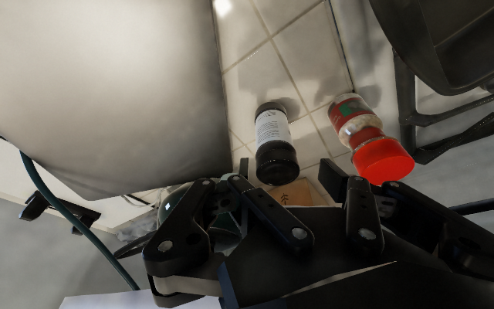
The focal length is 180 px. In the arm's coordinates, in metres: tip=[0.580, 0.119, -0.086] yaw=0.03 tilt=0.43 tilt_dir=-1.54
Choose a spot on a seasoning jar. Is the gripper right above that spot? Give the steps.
Seasoning jar: pixel (267, 127)
Where the gripper would land: (281, 162)
Offset right in the picture ~ -0.010 m
Offset up in the picture ~ 0.002 m
Picture right, in the arm's axes = (cos(yaw), sin(yaw)) = (cos(0.03), sin(0.03)) = (1.000, 0.030)
Picture up, in the arm's axes = (-sin(yaw), cos(yaw)) = (-0.030, 1.000)
Move = offset right * picture right + offset up * picture up = -0.010 * (1.000, 0.030) + 0.002 * (-0.030, 1.000) = (-0.010, 0.002) m
Target = tip + move = (0.580, 0.119) + (-0.010, 0.002) = (0.570, 0.121) m
Distance to move = sqrt((-0.010)**2 + 0.002**2) = 0.010 m
Lined up (within 0.02 m)? 0.010 < 0.02, so yes
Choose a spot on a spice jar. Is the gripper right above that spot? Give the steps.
Spice jar: pixel (355, 113)
Where the gripper would land: (281, 162)
Offset right in the picture ~ 0.087 m
Offset up in the picture ~ 0.016 m
Picture right, in the arm's axes = (cos(yaw), sin(yaw)) = (cos(0.03), sin(0.03)) = (1.000, 0.030)
Picture up, in the arm's axes = (-sin(yaw), cos(yaw)) = (-0.030, 1.000)
Move = offset right * picture right + offset up * picture up = 0.087 * (1.000, 0.030) + 0.016 * (-0.030, 1.000) = (0.087, 0.019) m
Target = tip + move = (0.580, 0.119) + (0.087, 0.019) = (0.667, 0.138) m
Distance to move = sqrt(0.087**2 + 0.019**2) = 0.089 m
Lined up (within 0.02 m)? 0.089 >= 0.02, so no
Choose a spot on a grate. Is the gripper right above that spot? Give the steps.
Grate: pixel (408, 96)
Where the gripper would land: (281, 162)
Offset right in the picture ~ 0.179 m
Offset up in the picture ~ 0.011 m
Picture right, in the arm's axes = (cos(yaw), sin(yaw)) = (cos(0.03), sin(0.03)) = (1.000, 0.030)
Picture up, in the arm's axes = (-sin(yaw), cos(yaw)) = (-0.030, 1.000)
Move = offset right * picture right + offset up * picture up = 0.179 * (1.000, 0.030) + 0.011 * (-0.030, 1.000) = (0.179, 0.016) m
Target = tip + move = (0.580, 0.119) + (0.179, 0.016) = (0.759, 0.135) m
Distance to move = sqrt(0.179**2 + 0.016**2) = 0.180 m
Lined up (within 0.02 m)? 0.180 >= 0.02, so no
